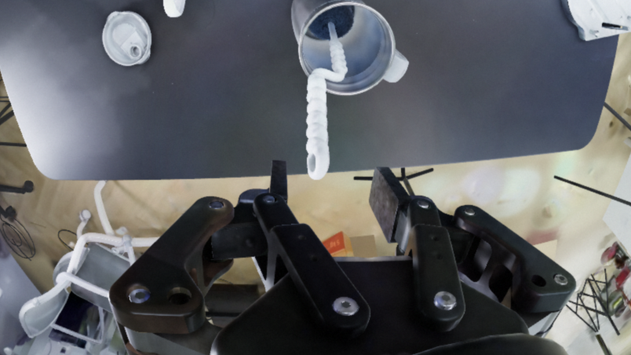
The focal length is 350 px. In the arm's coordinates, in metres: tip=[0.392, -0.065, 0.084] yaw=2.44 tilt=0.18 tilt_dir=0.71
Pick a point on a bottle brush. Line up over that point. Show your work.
Bottle brush: pixel (316, 109)
Going straight down, the gripper lands at: (317, 105)
Error right in the picture ~ 0.000 m
Error up in the picture ~ -0.001 m
Picture right, in the arm's axes = (cos(yaw), sin(yaw)) = (cos(2.44), sin(2.44)) = (-0.764, 0.645)
Picture up, in the arm's axes = (-sin(yaw), cos(yaw)) = (-0.645, -0.764)
Move = error right * picture right + error up * picture up = 0.000 * (-0.764, 0.645) + (-0.001) * (-0.645, -0.764) = (0.001, 0.001) m
Target = tip + move = (0.392, -0.065) + (0.001, 0.001) = (0.393, -0.064) m
Length of the move = sqrt(0.001**2 + 0.001**2) = 0.001 m
Lined up before moving (within 0.02 m)? 0.001 < 0.02, so yes
